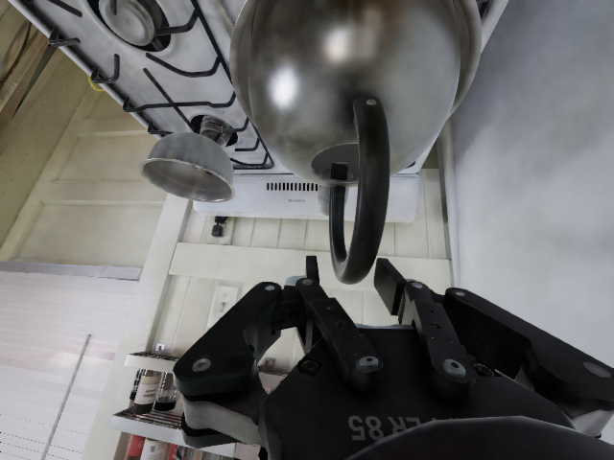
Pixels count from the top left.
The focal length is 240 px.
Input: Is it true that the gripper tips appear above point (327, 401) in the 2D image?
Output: Yes
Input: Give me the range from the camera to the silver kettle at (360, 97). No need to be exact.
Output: About 15 cm
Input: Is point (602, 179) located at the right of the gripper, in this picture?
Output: Yes
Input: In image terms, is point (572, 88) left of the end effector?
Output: No
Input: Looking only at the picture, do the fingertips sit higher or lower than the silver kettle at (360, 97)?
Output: Lower
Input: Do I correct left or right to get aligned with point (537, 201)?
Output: Right
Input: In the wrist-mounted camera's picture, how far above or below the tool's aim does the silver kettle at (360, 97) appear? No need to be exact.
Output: Up 11 cm
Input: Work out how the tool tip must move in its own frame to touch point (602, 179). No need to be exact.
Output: Right 26 cm, then up 6 cm, then forward 8 cm
